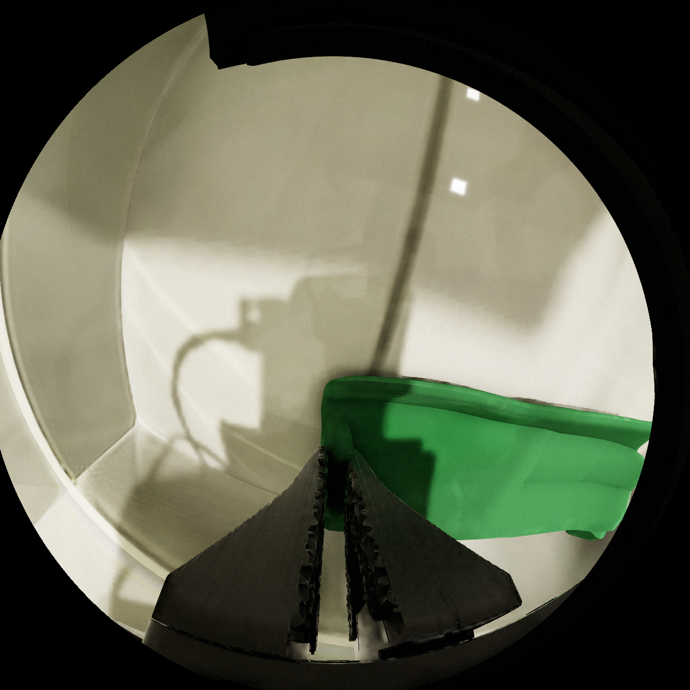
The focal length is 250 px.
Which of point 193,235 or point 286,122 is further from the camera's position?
point 193,235

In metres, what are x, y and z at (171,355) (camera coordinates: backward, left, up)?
(-0.111, 0.094, -0.006)

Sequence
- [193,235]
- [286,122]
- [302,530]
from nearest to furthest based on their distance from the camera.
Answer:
[302,530], [286,122], [193,235]

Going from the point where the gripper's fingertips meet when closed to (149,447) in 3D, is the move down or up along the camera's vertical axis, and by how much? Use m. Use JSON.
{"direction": "down", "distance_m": 0.029}

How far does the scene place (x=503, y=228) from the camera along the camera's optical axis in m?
0.069

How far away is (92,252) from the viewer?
0.246 ft

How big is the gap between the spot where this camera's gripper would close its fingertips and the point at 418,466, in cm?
3.6

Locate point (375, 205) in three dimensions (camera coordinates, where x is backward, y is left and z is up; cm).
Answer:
(-7.5, -1.1, 4.7)

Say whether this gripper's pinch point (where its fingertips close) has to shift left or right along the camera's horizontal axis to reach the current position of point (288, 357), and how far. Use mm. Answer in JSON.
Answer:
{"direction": "left", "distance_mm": 20}

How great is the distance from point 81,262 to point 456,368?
186 millimetres

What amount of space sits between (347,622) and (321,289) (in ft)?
0.520

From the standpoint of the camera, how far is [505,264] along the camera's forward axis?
0.074 m

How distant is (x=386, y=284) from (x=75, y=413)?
18.5cm

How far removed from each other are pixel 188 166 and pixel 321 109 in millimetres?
64

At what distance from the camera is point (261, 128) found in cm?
6.8

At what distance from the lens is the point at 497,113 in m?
0.052

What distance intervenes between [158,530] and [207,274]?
142 mm

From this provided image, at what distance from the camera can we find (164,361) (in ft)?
0.374

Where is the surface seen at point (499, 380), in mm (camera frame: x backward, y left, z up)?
(-88, -64, -15)

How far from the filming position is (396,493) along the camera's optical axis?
94 millimetres

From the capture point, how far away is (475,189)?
0.067 meters

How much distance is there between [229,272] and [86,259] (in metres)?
0.089

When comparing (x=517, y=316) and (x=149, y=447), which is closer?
(x=517, y=316)

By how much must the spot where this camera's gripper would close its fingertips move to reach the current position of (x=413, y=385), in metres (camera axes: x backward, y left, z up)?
(0.012, -0.027, 0.032)

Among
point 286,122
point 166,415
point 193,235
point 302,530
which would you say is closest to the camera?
point 302,530

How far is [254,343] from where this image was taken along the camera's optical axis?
100 millimetres
